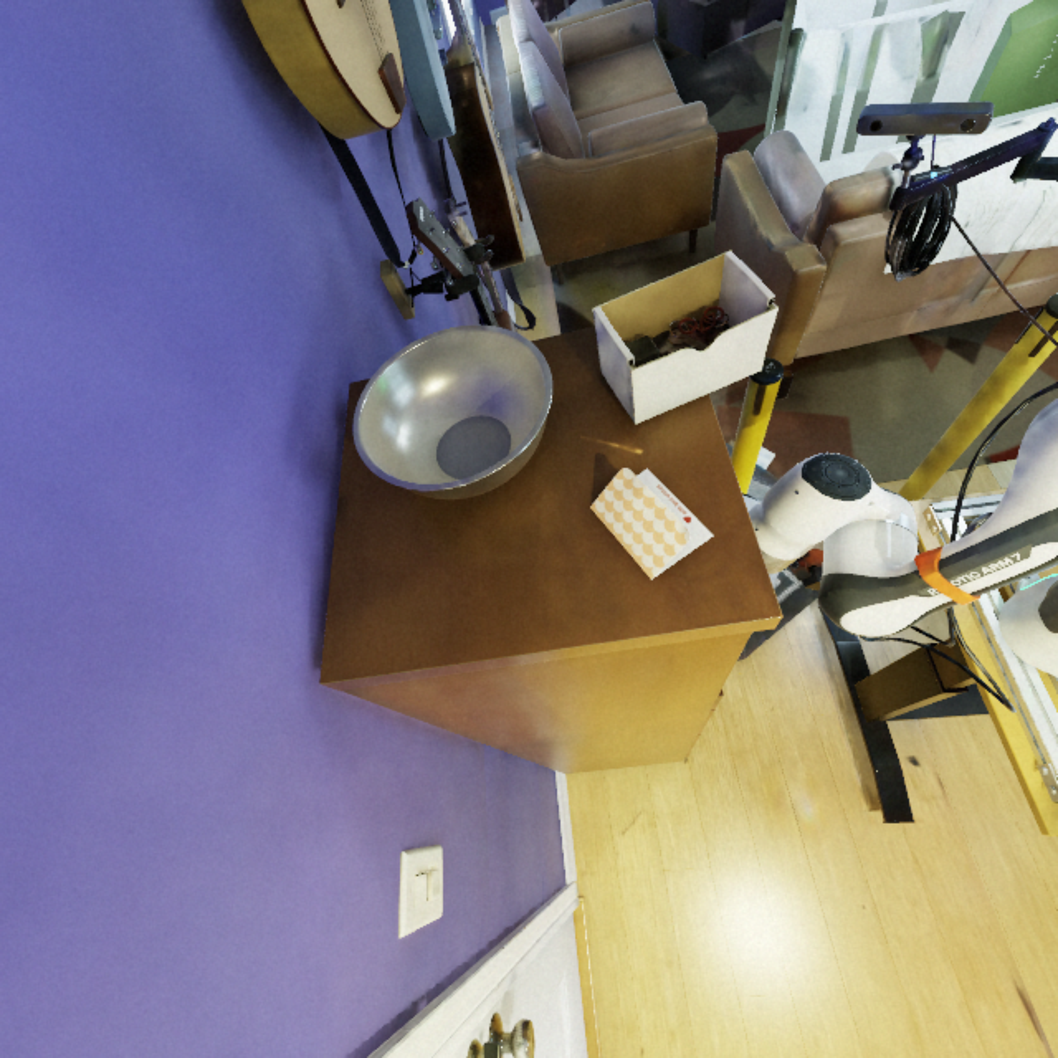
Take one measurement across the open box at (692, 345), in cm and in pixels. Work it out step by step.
Physical size: about 11.8 cm
Endpoints: (663, 277), (712, 391)
Size in pixels = sqrt((712 - 663)^2 + (391 - 277)^2) = 124 px
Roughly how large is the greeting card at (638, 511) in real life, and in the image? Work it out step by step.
Physical size: about 9.3 cm
Endpoints: (609, 482), (682, 557)
Size in pixels = sqrt((682 - 609)^2 + (557 - 482)^2) = 105 px
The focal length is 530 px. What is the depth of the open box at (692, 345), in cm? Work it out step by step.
Depth = focal length * physical size / size in pixels = 530 * 11.8 / 124 = 50.4 cm
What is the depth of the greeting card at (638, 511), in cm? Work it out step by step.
Depth = focal length * physical size / size in pixels = 530 * 9.3 / 105 = 46.9 cm
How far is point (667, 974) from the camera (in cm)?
148.1
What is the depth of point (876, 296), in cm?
185.2
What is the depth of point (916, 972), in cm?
138.0
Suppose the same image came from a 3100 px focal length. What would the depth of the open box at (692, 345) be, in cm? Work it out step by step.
Depth = focal length * physical size / size in pixels = 3100 * 11.8 / 124 = 295.0 cm
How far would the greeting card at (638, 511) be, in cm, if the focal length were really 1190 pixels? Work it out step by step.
Depth = focal length * physical size / size in pixels = 1190 * 9.3 / 105 = 105.4 cm
